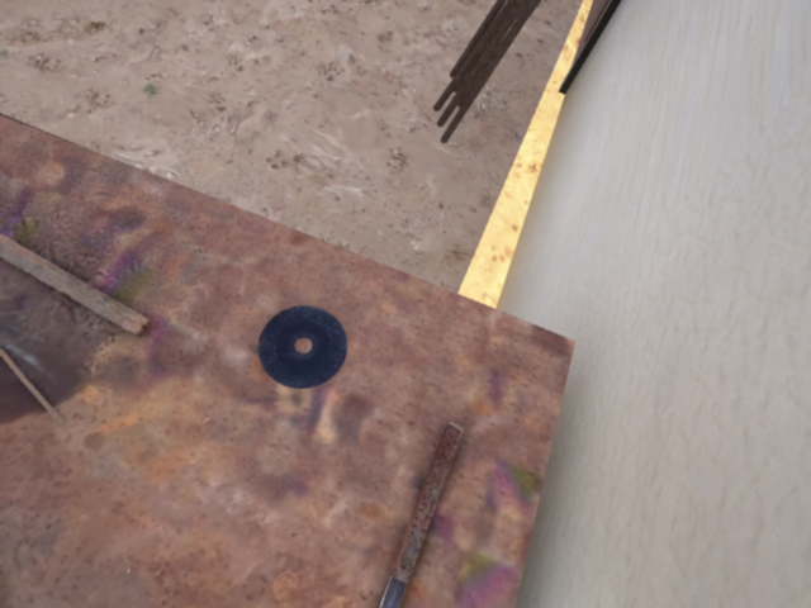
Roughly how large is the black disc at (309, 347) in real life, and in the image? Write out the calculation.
True span ~ 11.1 cm
Edges: (258, 347), (346, 347)
Span in pixels = 346 - 258 = 88 px
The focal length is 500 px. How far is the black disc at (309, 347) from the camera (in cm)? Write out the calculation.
Distance = focal length * true span / span in pixels = 500 * 11.1 / 88 = 63.1 cm
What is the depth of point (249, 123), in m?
1.817
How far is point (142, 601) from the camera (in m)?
0.506
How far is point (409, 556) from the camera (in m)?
0.540
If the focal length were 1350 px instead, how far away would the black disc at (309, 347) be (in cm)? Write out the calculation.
Distance = focal length * true span / span in pixels = 1350 * 11.1 / 88 = 170.3 cm
